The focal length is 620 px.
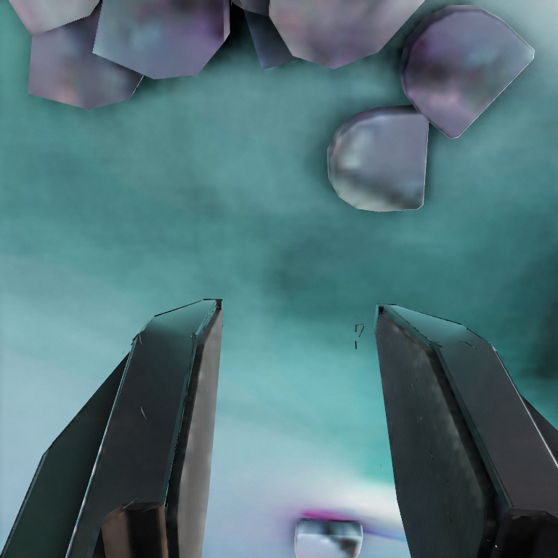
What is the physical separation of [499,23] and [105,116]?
0.068 m

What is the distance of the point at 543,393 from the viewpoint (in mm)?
147

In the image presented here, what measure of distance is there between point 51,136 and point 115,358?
0.175ft

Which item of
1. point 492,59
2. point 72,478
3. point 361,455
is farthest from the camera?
point 361,455

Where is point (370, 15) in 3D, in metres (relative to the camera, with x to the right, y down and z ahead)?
(0.013, -0.036, 0.084)

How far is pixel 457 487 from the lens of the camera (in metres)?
0.063

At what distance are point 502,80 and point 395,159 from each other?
0.069 ft

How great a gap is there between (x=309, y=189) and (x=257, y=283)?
0.024 meters

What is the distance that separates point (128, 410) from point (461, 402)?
3.5 centimetres

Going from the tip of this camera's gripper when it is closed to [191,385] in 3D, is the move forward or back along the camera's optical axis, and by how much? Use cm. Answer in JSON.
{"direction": "back", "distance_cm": 3.8}

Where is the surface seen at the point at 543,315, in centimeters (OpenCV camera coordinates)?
(5.7, 0.8, 13.4)

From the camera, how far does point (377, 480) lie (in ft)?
0.541

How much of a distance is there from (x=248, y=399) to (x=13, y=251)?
63mm

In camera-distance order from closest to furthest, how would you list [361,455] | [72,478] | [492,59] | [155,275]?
1. [72,478]
2. [492,59]
3. [155,275]
4. [361,455]

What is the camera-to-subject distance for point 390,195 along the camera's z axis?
0.368ft

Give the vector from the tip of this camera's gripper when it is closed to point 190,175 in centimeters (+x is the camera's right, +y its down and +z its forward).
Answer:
(-2.0, -2.5, 1.0)

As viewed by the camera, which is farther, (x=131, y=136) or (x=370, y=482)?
(x=370, y=482)

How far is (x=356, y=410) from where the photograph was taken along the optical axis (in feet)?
0.493

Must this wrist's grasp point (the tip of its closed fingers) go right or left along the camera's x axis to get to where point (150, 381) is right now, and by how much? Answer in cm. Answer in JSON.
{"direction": "left", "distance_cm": 1.7}

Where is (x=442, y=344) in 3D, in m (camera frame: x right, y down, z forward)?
(0.020, 0.008, 0.075)

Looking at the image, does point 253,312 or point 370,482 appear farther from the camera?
point 370,482

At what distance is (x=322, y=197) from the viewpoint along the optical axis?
118 mm

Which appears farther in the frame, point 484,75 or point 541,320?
point 541,320

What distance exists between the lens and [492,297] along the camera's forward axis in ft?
0.430

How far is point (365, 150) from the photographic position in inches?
4.23

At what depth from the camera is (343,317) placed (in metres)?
0.135

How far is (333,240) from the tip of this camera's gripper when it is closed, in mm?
24
